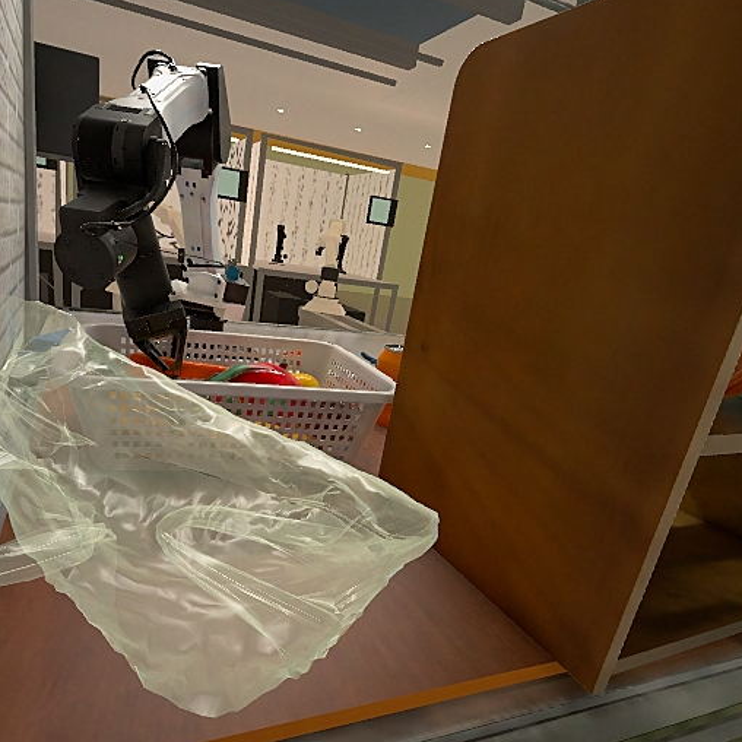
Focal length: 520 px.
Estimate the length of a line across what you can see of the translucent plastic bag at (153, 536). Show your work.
True span ≈ 13.9 cm
Endpoints: (106, 638), (215, 404)
Span in pixels = √((215 − 106)² + (638 − 404)²) = 258 px
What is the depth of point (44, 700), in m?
0.267
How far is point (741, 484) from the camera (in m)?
0.511
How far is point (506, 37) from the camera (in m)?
0.375
